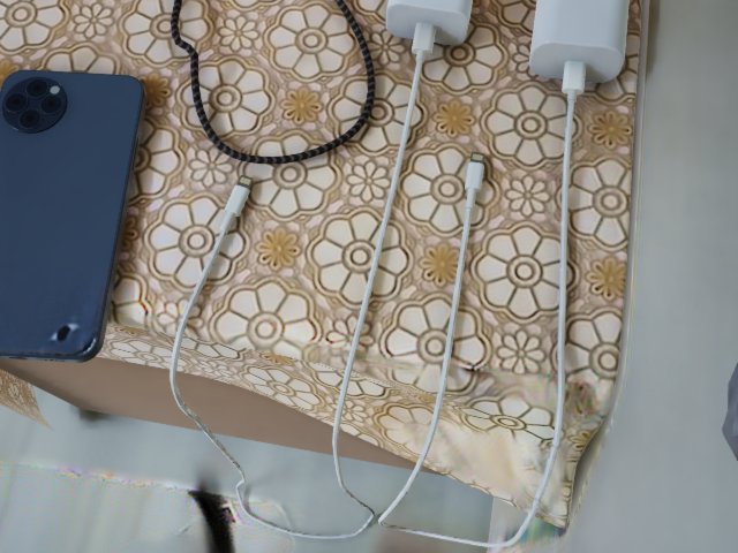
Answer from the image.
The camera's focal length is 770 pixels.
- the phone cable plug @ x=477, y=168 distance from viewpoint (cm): 37.3
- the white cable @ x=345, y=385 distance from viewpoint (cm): 34.4
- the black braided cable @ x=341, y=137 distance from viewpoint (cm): 37.9
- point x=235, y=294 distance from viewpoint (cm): 35.7
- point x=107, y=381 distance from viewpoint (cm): 59.5
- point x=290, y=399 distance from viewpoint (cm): 42.1
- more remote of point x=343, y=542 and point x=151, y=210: point x=343, y=542
